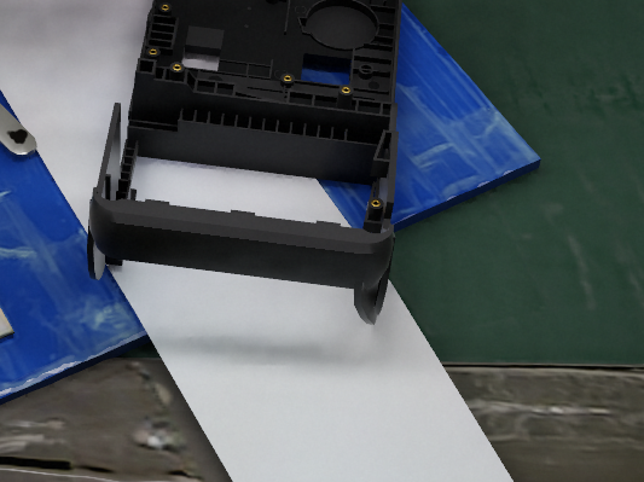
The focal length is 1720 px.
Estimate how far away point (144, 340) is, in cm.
45.7
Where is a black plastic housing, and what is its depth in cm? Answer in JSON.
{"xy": [253, 79], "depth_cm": 50.5}
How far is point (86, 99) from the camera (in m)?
0.50
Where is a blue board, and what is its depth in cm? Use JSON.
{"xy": [27, 277], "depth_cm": 46.4}
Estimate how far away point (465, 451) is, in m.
0.43
